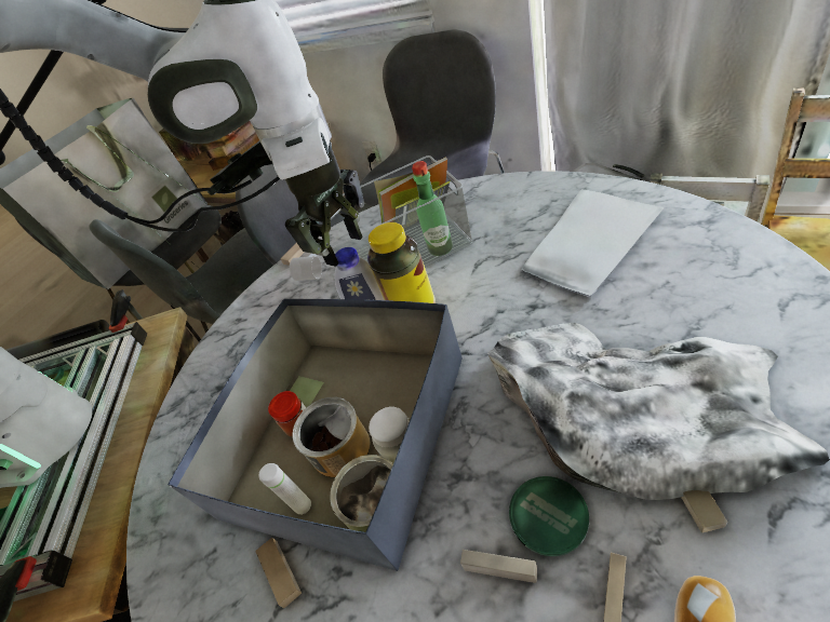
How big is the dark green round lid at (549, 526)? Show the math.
Actual size ≈ 8.7 cm
Edge pixels: (549, 476), (549, 556)
Size in the image = 556 - 476 = 80 px
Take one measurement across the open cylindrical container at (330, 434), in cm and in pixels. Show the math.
Actual size ≈ 8.1 cm
Edge pixels: (303, 454), (357, 416)
Size in the image = √((357 - 303)² + (454 - 416)²) = 66 px
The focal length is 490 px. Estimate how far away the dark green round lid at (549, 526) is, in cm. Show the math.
Depth = focal length × actual size / size in the image = 490 × 8.7 / 80 = 53.3 cm
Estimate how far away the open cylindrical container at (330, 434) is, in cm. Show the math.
Depth = focal length × actual size / size in the image = 490 × 8.1 / 66 = 60.1 cm
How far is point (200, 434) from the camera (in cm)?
61.1
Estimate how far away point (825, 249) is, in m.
1.331
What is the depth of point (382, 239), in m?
0.718
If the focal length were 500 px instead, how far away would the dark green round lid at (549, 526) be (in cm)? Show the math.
Depth = focal length × actual size / size in the image = 500 × 8.7 / 80 = 54.4 cm
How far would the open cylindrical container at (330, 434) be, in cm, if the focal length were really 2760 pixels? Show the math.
Depth = focal length × actual size / size in the image = 2760 × 8.1 / 66 = 338.7 cm
